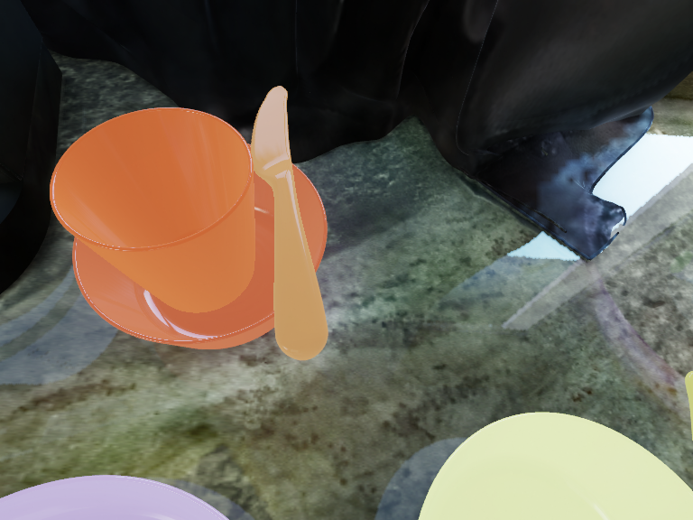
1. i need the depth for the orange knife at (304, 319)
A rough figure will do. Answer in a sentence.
I'd say 16 centimeters.
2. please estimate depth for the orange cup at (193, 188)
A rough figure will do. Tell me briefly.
21 centimeters or so.
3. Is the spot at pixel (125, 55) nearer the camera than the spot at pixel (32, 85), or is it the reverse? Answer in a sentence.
The nearer one is the spot at pixel (32, 85).
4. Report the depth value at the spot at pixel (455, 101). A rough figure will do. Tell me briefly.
Close to 28 centimeters.
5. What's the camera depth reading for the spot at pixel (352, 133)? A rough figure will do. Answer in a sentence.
That's 29 centimeters.
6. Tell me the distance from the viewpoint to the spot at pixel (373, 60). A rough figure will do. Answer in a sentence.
It's about 29 centimeters away.
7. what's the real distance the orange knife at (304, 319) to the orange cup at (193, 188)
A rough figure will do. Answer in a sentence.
My estimate is 11 centimeters.
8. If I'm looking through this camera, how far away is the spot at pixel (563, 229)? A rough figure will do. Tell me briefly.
Depth: 26 centimeters.
